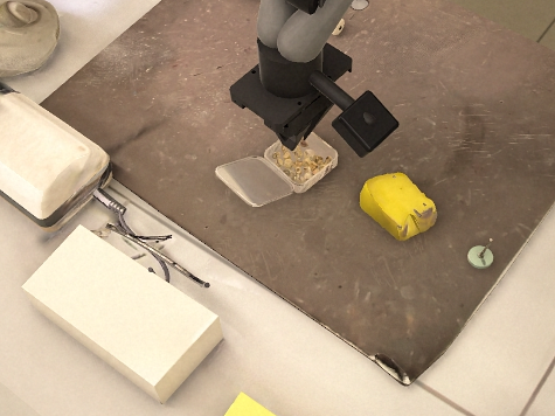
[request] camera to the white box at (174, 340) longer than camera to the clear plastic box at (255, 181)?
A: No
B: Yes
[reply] A: No
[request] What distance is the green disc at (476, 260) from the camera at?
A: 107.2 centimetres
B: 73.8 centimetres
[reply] B: 73.8 centimetres
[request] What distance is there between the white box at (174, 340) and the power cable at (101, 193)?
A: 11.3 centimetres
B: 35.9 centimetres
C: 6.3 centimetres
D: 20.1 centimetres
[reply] D: 20.1 centimetres
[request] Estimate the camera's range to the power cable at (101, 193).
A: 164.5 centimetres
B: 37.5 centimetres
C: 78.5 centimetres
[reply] C: 78.5 centimetres
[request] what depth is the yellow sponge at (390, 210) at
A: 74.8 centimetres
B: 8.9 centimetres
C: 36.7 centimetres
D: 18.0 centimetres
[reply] A: 74.8 centimetres
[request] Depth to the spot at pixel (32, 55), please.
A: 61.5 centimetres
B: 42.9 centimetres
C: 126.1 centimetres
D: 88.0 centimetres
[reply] D: 88.0 centimetres
